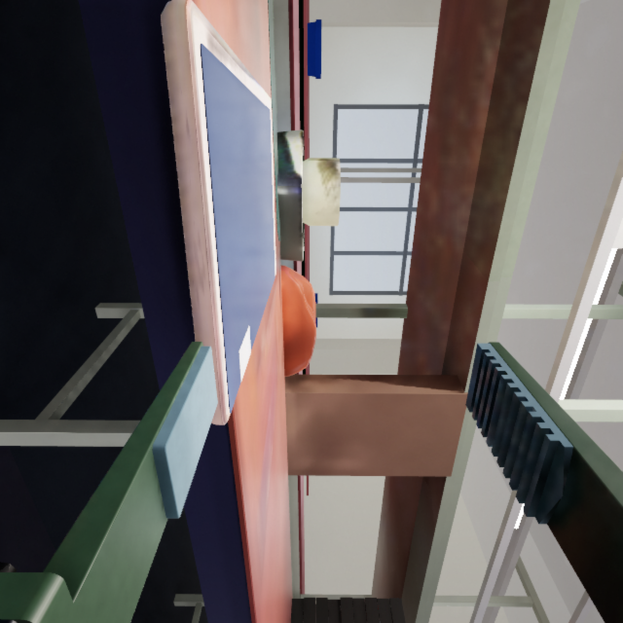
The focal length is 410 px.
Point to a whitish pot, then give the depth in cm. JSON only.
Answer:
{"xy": [303, 186], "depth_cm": 68.1}

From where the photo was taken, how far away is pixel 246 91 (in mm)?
266

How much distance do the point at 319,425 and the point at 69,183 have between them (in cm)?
104.0

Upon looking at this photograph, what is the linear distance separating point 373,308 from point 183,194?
125.0cm

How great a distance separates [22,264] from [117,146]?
3.385 feet

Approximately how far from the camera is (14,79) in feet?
3.317

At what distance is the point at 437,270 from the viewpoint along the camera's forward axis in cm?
105.9

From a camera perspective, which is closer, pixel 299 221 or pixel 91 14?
pixel 91 14

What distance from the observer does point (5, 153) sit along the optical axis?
983mm

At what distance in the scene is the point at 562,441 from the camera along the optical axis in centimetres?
9.1

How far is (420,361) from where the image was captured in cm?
122.9

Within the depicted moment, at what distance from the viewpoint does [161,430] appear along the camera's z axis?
95 mm

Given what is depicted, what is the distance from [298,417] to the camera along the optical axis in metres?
0.866

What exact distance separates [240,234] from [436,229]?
914 millimetres

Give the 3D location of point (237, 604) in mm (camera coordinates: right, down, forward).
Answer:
(-76, 300, 424)

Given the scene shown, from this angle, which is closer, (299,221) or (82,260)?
(299,221)

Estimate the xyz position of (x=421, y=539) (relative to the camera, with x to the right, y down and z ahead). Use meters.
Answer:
(0.315, 0.650, 1.177)

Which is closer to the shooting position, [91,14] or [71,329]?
[91,14]
